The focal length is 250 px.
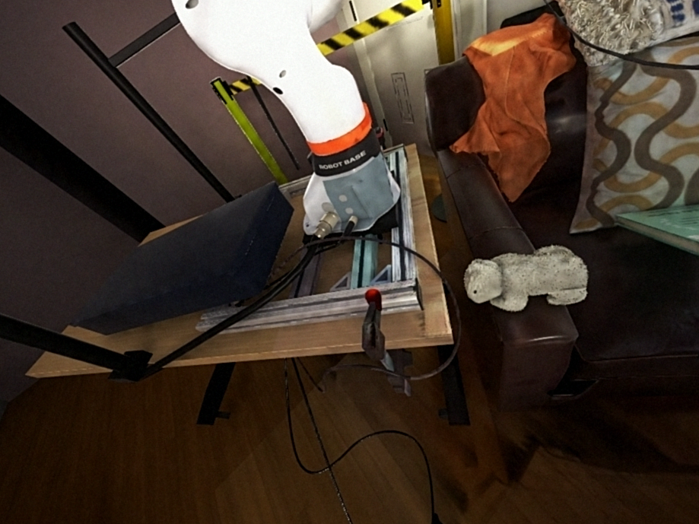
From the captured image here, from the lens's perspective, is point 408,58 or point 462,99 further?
point 408,58

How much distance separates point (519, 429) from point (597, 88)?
97.9 cm

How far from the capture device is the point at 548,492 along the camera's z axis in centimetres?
67.9

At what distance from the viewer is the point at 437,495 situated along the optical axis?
30.42 inches

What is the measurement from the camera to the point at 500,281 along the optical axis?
385mm

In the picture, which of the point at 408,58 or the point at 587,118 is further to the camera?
the point at 408,58

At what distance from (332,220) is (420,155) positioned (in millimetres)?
1918

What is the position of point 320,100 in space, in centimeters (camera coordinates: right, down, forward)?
(-3.9, -22.6, 35.4)

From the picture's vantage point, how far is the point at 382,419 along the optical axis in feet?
3.17

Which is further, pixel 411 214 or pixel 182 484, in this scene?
pixel 182 484

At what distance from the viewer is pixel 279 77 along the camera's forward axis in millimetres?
324

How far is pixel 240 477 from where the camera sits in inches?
41.66

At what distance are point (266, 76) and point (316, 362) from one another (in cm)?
117.0

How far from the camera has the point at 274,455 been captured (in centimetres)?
105.5

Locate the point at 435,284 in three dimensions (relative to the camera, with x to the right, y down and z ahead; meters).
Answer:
(0.145, 0.036, 0.409)

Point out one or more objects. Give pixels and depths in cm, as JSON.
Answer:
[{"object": "white stuffed toy", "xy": [549, 266], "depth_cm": 35.6}, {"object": "barrier post", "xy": [218, 90], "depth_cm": 142.2}, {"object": "orange cloth", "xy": [511, 79], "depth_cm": 63.3}, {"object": "dark rectangular block", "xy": [195, 251], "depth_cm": 55.0}]

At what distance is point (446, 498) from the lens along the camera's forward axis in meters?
0.76

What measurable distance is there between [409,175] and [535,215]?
0.41 metres
